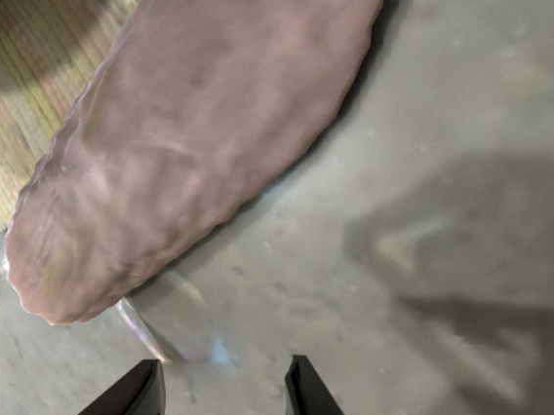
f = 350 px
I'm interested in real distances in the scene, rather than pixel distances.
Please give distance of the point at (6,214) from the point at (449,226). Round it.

Roughly 11 inches.

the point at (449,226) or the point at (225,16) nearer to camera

The point at (225,16).

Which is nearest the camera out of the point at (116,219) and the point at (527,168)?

The point at (527,168).

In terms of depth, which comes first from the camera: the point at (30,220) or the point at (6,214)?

The point at (30,220).

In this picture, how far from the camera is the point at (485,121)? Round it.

Roughly 5 inches.

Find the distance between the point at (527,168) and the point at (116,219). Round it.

Roughly 6 inches.

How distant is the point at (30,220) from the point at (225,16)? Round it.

Roughly 5 inches.

